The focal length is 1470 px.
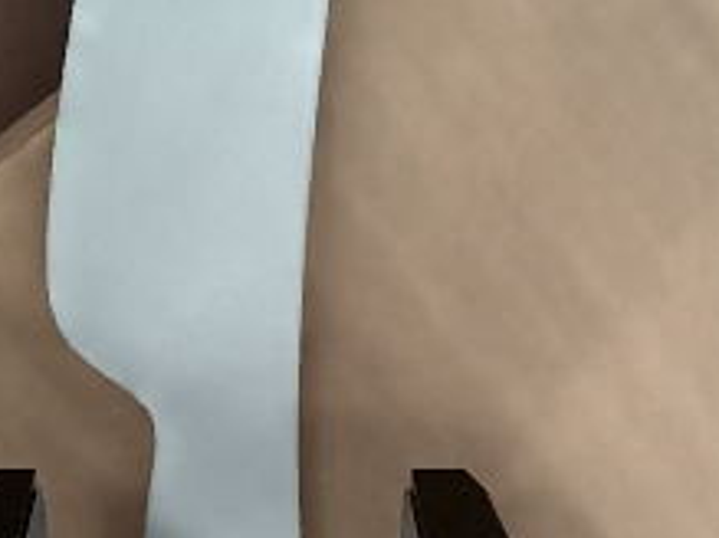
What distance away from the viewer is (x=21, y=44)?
15.3cm

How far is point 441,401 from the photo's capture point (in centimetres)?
15.6

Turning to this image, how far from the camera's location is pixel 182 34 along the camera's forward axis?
0.135 metres

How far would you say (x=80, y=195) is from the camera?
14.0 cm

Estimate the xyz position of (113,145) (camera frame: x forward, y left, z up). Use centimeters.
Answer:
(13.9, 2.3, 1.2)

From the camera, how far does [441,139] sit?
5.71 inches

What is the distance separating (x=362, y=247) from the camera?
149 millimetres

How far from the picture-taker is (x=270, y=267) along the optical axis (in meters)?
0.145

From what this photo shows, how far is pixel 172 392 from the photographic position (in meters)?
0.149

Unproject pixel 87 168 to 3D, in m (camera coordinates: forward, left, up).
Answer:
(0.139, 0.026, 0.010)

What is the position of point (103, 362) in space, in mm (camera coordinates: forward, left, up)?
(147, 26, -9)

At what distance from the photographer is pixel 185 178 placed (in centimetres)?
14.0
